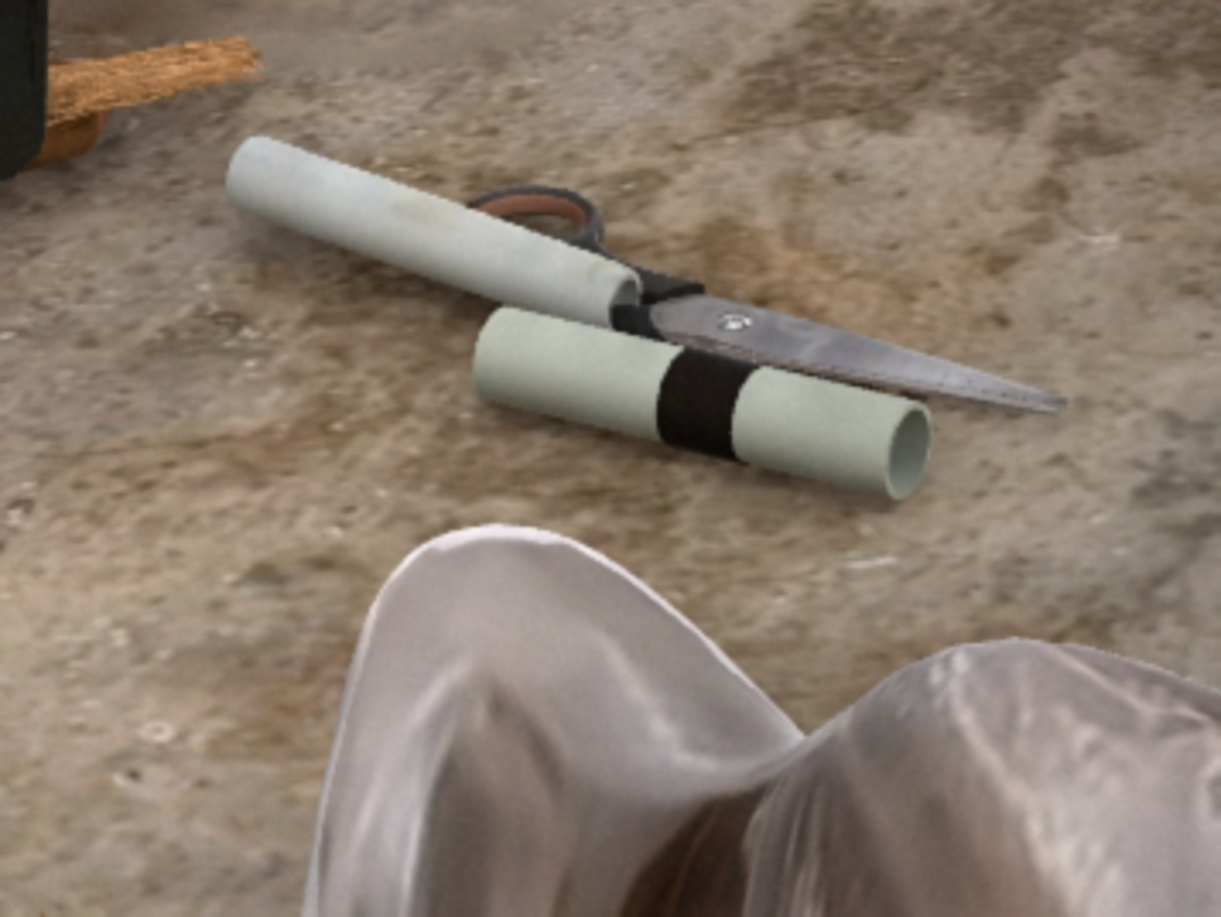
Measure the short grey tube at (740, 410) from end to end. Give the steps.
True size ≈ 8.8 cm
Edges: (475, 349), (929, 454)
Size in pixels = √((929 - 475)² + (454 - 349)²) = 466 px
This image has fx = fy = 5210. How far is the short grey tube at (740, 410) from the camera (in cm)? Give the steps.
Distance = focal length · true size / size in pixels = 5210 · 8.8 / 466 = 98.4 cm
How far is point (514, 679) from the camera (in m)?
0.679
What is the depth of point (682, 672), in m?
0.672
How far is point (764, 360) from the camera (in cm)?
97.8
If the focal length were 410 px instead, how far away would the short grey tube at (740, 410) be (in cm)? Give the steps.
Distance = focal length · true size / size in pixels = 410 · 8.8 / 466 = 7.7 cm
